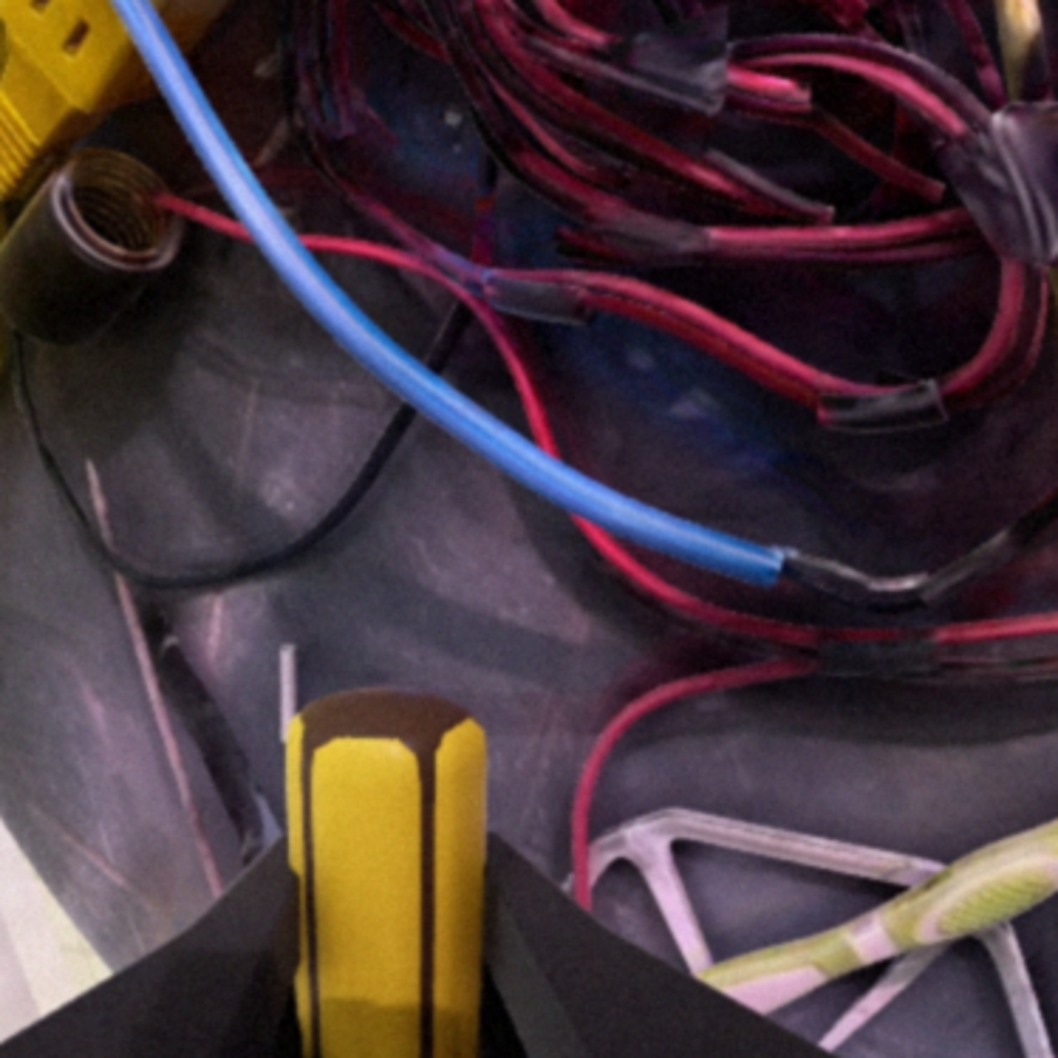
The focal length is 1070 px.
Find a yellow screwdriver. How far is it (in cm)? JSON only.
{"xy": [357, 793], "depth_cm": 9.3}
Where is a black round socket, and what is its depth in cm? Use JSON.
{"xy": [52, 298], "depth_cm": 25.3}
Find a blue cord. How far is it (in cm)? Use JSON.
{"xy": [728, 555], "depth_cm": 16.8}
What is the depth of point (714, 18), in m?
0.134
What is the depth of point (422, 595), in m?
0.247
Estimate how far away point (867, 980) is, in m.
0.199
